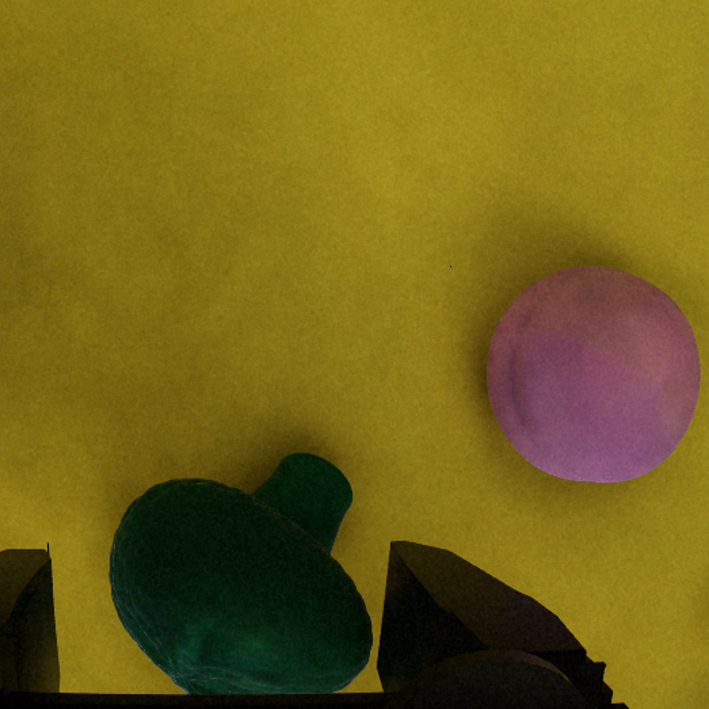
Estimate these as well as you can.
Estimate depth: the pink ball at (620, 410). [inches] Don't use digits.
six inches
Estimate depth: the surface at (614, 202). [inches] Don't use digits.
seven inches
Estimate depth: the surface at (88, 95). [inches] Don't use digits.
seven inches
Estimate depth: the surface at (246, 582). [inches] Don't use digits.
five inches
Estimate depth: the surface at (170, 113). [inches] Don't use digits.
seven inches
